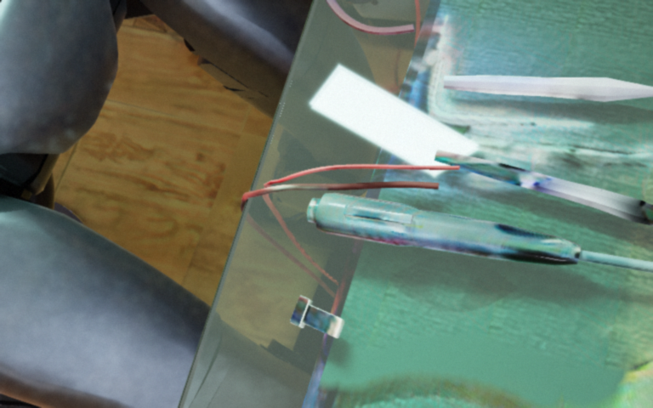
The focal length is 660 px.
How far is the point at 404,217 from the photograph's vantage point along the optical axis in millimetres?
269

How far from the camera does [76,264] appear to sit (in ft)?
1.114

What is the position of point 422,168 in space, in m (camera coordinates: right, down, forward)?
(0.041, -0.015, 0.288)

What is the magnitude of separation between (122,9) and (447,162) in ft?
0.732

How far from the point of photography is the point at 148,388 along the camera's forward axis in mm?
364

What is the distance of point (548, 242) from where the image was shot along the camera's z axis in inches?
10.20

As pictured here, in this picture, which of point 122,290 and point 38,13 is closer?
point 38,13

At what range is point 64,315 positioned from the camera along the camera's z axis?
334 mm

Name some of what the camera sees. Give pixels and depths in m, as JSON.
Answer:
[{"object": "small blue-white connector", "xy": [332, 322], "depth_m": 0.277}]

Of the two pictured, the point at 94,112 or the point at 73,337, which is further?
the point at 94,112

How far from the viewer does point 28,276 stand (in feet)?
1.067

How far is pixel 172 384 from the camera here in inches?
14.70

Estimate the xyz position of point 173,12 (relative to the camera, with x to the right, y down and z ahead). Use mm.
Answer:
(-94, -118, 408)

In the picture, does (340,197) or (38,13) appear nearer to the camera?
(340,197)

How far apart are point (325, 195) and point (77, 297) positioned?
0.479 feet

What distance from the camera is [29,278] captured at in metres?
0.325

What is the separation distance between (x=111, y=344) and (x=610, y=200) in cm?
25.3

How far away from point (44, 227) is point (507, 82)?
9.21 inches
